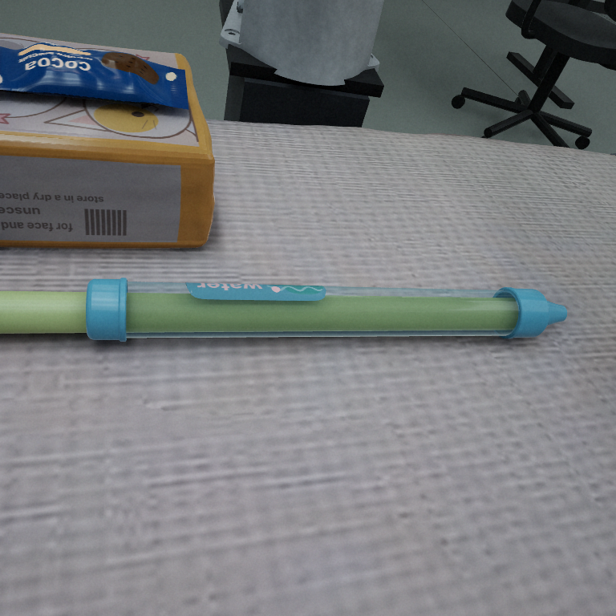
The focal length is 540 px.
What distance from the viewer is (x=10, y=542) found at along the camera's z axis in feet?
0.715

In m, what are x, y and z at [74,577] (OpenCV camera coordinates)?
(-0.093, 0.107, 0.214)

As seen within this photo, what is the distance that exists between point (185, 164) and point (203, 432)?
15.5 cm

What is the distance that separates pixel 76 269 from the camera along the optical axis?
0.327 m

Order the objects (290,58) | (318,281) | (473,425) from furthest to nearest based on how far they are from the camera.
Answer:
(290,58) → (318,281) → (473,425)

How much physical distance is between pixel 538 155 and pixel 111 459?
0.541m

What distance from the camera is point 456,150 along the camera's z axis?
21.89 inches

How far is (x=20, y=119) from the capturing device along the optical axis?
29.5cm

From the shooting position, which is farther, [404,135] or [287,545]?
[404,135]

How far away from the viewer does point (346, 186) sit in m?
0.460

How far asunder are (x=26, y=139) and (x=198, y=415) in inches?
6.76

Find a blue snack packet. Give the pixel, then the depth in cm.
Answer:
(168,87), 34.4 cm

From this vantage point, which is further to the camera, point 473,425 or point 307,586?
point 473,425

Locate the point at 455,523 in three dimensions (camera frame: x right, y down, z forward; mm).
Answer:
(73, 107, 268)

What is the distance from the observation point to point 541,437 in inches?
12.51

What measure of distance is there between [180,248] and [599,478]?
29.1cm

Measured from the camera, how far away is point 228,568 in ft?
0.754

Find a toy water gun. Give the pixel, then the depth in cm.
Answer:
[530,311], 35.0 cm

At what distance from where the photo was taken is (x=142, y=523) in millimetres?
234
